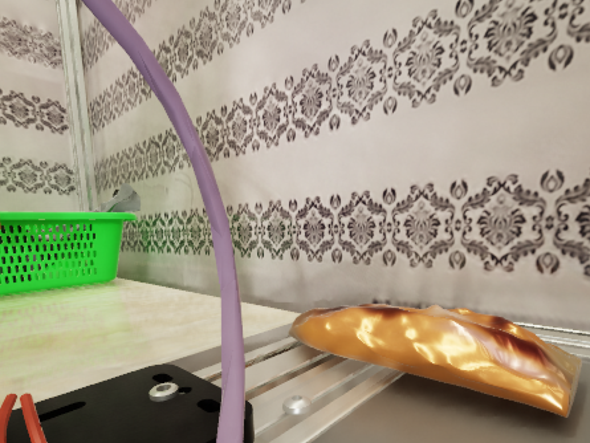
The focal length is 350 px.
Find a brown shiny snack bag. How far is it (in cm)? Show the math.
Position in the image: (446, 334)
Endpoints: (314, 307), (579, 379)
Apparent size = √((579 − 314)² + (379 − 307)²) = 275 px
True size ≈ 12.7 cm
Distance from the camera = focal length × true size / apparent size = 350 × 12.7 / 275 = 16.2 cm
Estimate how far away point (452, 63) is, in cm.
26.5
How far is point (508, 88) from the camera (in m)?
0.242
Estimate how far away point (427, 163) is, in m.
0.285
